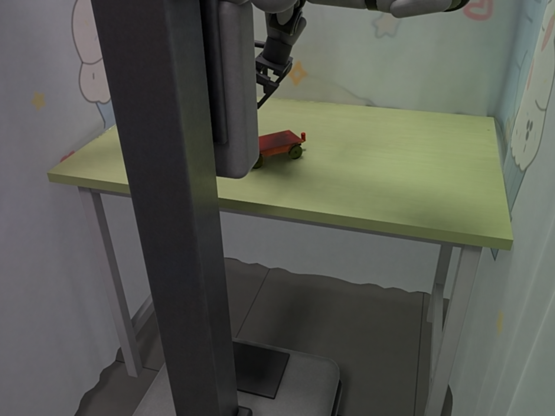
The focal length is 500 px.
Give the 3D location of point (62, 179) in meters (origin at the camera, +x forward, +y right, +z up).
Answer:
(1.158, -0.500, 0.066)

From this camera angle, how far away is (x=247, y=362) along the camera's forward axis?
1.340 metres

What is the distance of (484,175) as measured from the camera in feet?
3.633

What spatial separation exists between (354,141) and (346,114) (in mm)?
184

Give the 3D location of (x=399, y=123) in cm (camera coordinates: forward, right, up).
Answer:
(136.4, 33.4, 23.2)

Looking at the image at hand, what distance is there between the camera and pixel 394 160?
1176 mm

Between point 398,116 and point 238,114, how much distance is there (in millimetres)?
744

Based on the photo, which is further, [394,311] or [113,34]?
[394,311]

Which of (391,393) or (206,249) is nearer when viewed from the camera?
(206,249)

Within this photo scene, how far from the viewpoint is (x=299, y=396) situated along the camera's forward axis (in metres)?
1.256

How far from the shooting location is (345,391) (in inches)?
59.37

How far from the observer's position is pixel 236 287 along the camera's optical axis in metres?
1.914

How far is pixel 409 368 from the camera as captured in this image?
62.09 inches

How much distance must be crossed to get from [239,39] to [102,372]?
4.125 feet

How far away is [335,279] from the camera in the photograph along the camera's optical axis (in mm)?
1945

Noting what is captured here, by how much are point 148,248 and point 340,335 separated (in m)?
1.061

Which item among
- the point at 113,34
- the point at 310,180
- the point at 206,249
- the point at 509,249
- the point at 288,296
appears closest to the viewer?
the point at 113,34
